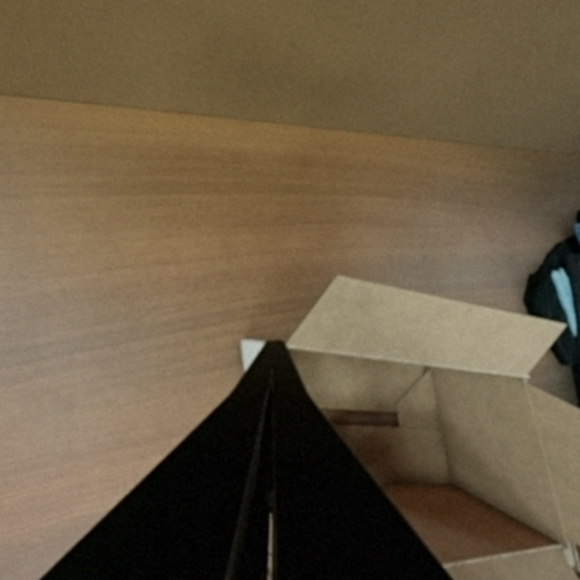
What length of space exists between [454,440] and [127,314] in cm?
38.7

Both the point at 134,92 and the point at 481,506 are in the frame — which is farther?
the point at 481,506

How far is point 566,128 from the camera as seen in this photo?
0.491 m

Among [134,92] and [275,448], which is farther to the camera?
[134,92]

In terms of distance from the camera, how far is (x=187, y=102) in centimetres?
30.7

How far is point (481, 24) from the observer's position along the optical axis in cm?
27.0

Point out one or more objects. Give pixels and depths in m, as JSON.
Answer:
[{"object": "light blue cloth", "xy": [560, 279], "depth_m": 0.448}]

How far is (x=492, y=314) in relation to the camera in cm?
21.4

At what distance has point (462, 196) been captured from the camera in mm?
463

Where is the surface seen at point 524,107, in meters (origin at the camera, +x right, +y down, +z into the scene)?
(0.332, -0.261, 0.412)

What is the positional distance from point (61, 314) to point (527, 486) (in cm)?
45.3

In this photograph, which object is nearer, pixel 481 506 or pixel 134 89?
pixel 134 89

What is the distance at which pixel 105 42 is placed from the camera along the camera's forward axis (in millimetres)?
232

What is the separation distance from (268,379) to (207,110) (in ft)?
1.154

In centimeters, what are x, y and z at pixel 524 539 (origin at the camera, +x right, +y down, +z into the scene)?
(20.1, 21.3, 26.2)

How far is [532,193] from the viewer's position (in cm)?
53.0

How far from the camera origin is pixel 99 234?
0.903ft

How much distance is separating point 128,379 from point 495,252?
0.533m
